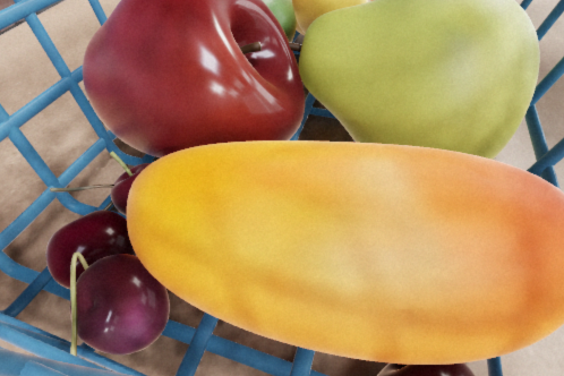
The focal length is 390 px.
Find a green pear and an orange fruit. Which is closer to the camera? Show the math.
Green pear: pixel (447, 54), depth ~ 10.9 cm
Orange fruit: pixel (497, 281), depth ~ 6.5 cm
Depths: 6.5 < 10.9
Closer: orange fruit
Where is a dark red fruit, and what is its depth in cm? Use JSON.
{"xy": [161, 65], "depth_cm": 11.1}
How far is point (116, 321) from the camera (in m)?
0.094
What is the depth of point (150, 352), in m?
0.111
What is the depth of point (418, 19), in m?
0.115
